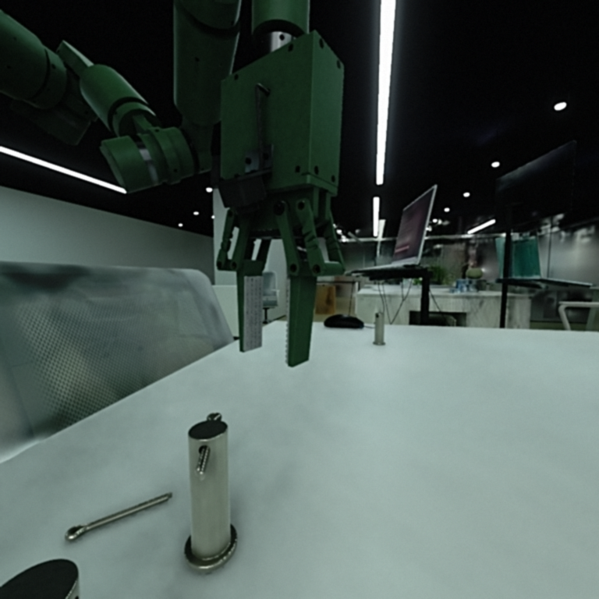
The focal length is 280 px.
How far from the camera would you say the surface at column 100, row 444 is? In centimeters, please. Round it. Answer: 24
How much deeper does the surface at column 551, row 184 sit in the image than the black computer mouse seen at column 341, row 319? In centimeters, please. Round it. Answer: 67
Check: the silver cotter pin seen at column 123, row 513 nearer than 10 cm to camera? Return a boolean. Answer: false
